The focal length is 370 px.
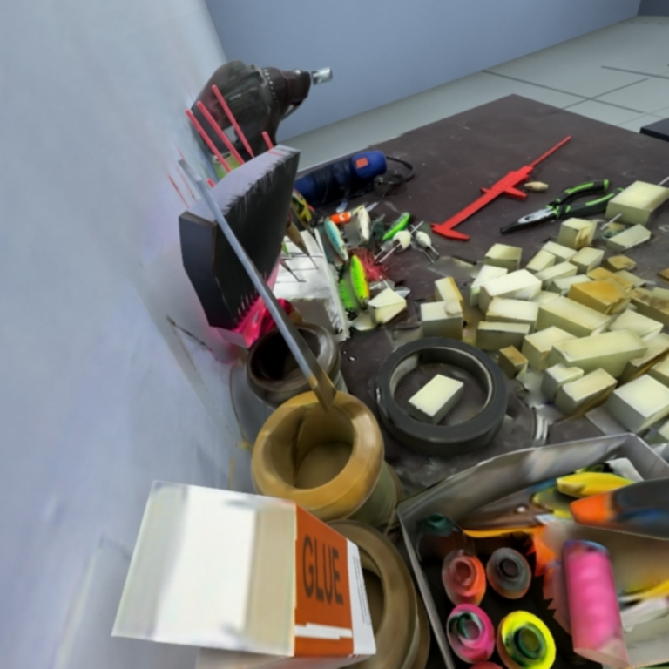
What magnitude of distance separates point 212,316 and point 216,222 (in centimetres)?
8.1

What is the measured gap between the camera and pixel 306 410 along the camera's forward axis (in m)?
0.237

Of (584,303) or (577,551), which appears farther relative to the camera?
(584,303)

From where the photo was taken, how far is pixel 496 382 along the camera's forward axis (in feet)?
1.005

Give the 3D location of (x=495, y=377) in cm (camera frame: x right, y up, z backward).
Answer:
(13.6, -3.7, -31.0)

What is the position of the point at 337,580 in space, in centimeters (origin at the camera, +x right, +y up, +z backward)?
(0.1, -8.9, -13.3)

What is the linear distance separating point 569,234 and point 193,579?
18.86 inches

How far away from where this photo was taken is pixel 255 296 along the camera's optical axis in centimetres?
29.5

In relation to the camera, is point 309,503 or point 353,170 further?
point 353,170

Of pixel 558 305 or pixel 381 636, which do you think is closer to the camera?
pixel 381 636

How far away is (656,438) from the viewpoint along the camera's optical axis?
0.830 ft

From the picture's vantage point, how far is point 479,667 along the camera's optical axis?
0.562ft

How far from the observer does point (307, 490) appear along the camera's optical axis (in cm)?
19.5

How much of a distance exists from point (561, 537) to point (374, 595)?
0.116 m

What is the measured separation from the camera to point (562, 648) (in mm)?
204

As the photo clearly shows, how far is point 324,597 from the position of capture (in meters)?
0.118

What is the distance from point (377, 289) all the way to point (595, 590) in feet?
1.098
